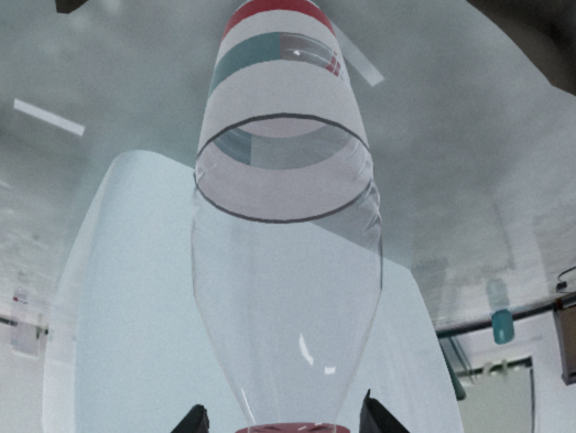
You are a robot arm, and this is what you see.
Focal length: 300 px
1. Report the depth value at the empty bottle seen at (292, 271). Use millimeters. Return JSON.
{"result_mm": 63}
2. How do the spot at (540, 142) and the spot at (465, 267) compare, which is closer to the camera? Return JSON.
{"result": "spot at (540, 142)"}
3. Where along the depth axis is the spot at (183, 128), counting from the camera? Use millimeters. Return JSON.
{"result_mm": 235}
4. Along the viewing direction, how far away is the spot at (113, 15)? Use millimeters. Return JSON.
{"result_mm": 136}
